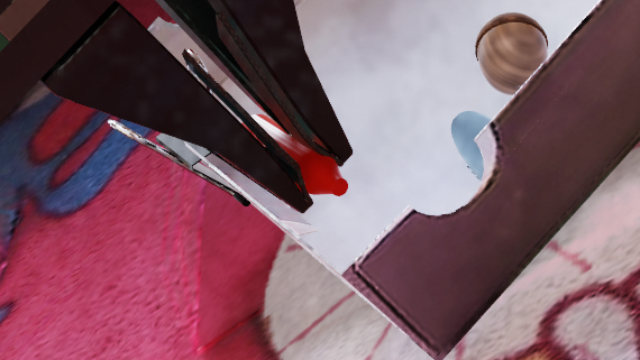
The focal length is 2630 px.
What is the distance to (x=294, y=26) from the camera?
51.2 cm

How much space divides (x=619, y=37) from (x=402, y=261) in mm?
72

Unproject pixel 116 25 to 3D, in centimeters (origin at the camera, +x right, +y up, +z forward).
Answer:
(-3.7, 2.8, 48.3)

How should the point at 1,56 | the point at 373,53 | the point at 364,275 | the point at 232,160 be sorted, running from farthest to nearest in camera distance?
the point at 373,53 → the point at 364,275 → the point at 232,160 → the point at 1,56

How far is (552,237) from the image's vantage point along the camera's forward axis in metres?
0.614

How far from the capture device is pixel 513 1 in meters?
0.700

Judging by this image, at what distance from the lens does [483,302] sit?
0.613 meters

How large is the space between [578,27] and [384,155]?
0.356 ft

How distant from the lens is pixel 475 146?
2.107ft

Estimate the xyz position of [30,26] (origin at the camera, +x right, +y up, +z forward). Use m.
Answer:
(-0.052, 0.028, 0.475)

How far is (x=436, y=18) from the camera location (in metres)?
0.725

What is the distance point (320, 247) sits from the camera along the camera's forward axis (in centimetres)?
68.5

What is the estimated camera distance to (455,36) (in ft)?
2.329

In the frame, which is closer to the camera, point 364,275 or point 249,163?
point 249,163

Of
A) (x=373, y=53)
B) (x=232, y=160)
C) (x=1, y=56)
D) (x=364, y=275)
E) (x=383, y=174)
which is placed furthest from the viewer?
(x=373, y=53)

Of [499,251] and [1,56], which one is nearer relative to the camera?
[1,56]

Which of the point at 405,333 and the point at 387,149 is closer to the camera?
the point at 405,333

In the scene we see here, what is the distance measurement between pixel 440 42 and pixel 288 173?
18.9 cm

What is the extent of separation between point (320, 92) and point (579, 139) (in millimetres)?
103

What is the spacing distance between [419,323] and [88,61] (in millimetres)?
152

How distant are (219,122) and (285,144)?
37 mm

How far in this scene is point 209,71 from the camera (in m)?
0.799

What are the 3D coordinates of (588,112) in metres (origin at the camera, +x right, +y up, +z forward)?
(0.062, 0.016, 0.608)
